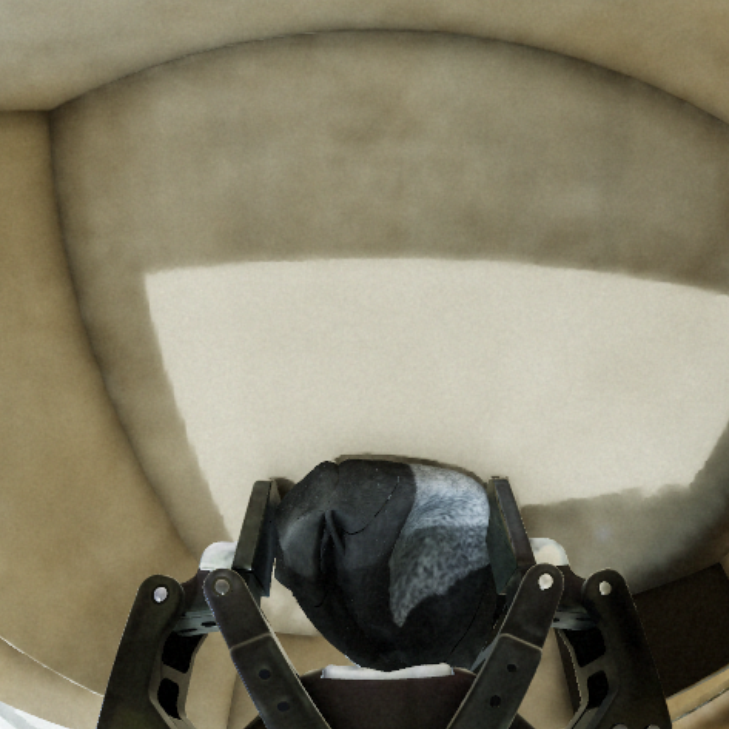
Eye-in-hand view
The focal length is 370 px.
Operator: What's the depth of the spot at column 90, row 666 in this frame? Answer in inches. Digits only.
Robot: 2.8
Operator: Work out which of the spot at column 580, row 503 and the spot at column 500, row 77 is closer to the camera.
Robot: spot at column 500, row 77
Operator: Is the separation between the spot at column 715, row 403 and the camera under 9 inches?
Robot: Yes
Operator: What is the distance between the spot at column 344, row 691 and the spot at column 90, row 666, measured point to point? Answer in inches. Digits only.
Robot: 3.8
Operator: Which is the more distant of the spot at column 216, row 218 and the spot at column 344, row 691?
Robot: spot at column 216, row 218
